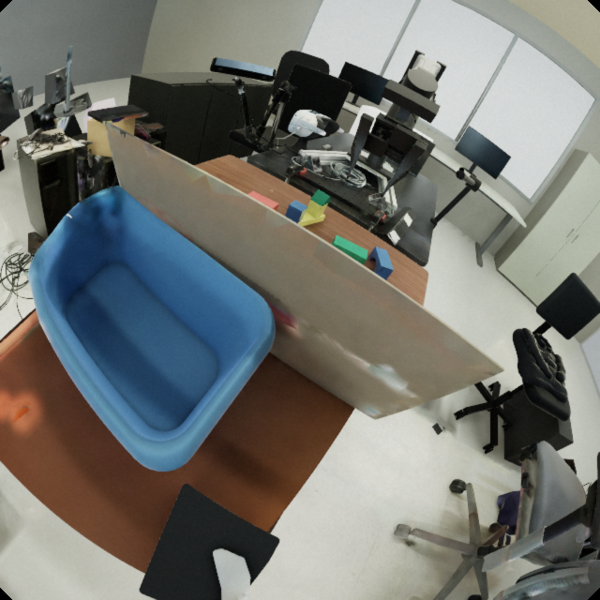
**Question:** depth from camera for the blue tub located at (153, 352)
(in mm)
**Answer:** 421 mm

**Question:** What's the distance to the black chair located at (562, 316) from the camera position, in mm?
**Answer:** 1068 mm

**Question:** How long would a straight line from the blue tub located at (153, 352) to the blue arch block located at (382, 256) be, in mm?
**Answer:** 445 mm

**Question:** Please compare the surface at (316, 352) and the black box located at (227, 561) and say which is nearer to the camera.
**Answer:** the black box located at (227, 561)

